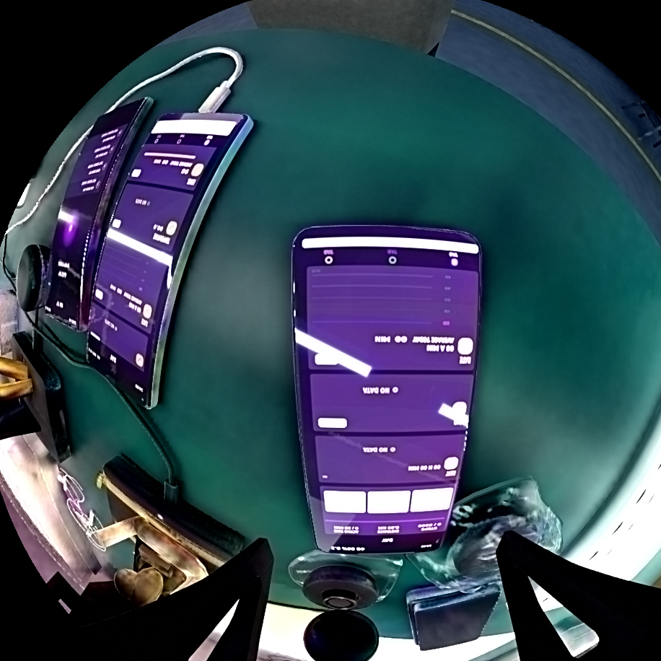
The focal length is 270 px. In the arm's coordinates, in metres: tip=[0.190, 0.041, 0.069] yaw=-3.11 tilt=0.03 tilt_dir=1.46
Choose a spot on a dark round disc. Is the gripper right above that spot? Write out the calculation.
Dark round disc: pixel (350, 638)
Where the gripper would land: (384, 492)
Offset right in the picture: about -0.020 m
Offset up in the picture: about -0.138 m
Picture right, in the arm's axes = (cos(yaw), sin(yaw)) = (cos(-3.11), sin(-3.11)) = (-1.000, -0.032)
Picture up, in the arm's axes = (-sin(yaw), cos(yaw)) = (0.032, -1.000)
Move = offset right * picture right + offset up * picture up = -0.020 * (-1.000, -0.032) + (-0.138) * (0.032, -1.000) = (0.016, 0.139) m
Target = tip + move = (0.190, 0.041) + (0.016, 0.139) = (0.206, 0.180) m
Distance to move = sqrt(0.016^2 + 0.139^2) = 0.140 m
Lined up (within 0.02 m)? 0.140 >= 0.02, so no
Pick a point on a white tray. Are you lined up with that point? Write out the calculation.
White tray: pixel (653, 457)
Where the gripper would land: (384, 492)
Offset right in the picture: about 0.212 m
Offset up in the picture: about -0.009 m (as if seen from straight overhead; perspective puts the point's pixel above the landing spot)
Picture right, in the arm's axes = (cos(yaw), sin(yaw)) = (cos(-3.11), sin(-3.11)) = (-1.000, -0.032)
Picture up, in the arm's axes = (-sin(yaw), cos(yaw)) = (0.032, -1.000)
Move = offset right * picture right + offset up * picture up = 0.212 * (-1.000, -0.032) + (-0.009) * (0.032, -1.000) = (-0.212, 0.002) m
Target = tip + move = (0.190, 0.041) + (-0.212, 0.002) = (-0.022, 0.043) m
Distance to move = sqrt((-0.212)^2 + 0.002^2) = 0.212 m
Lined up (within 0.02 m)? 0.212 >= 0.02, so no
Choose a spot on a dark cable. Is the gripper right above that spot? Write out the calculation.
Dark cable: pixel (171, 486)
Where the gripper would land: (384, 492)
Offset right in the picture: about -0.131 m
Offset up in the picture: about -0.017 m (as if seen from straight overhead; perspective puts the point's pixel above the landing spot)
Picture right, in the arm's axes = (cos(yaw), sin(yaw)) = (cos(-3.11), sin(-3.11)) = (-1.000, -0.032)
Picture up, in the arm's axes = (-sin(yaw), cos(yaw)) = (0.032, -1.000)
Move = offset right * picture right + offset up * picture up = -0.131 * (-1.000, -0.032) + (-0.017) * (0.032, -1.000) = (0.130, 0.021) m
Target = tip + move = (0.190, 0.041) + (0.130, 0.021) = (0.320, 0.062) m
Distance to move = sqrt(0.130^2 + 0.021^2) = 0.132 m
Lined up (within 0.02 m)? 0.132 >= 0.02, so no
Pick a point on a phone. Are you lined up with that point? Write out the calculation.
Phone: pixel (384, 358)
Where the gripper would land: (384, 492)
Offset right in the picture: about -0.001 m
Offset up in the picture: about 0.064 m
Picture right, in the arm's axes = (cos(yaw), sin(yaw)) = (cos(-3.11), sin(-3.11)) = (-1.000, -0.032)
Picture up, in the arm's axes = (-sin(yaw), cos(yaw)) = (0.032, -1.000)
Move = offset right * picture right + offset up * picture up = -0.001 * (-1.000, -0.032) + 0.064 * (0.032, -1.000) = (0.003, -0.064) m
Target = tip + move = (0.190, 0.041) + (0.003, -0.064) = (0.193, -0.023) m
Distance to move = sqrt(0.003^2 + (-0.064)^2) = 0.064 m
Lined up (within 0.02 m)? 0.064 >= 0.02, so no
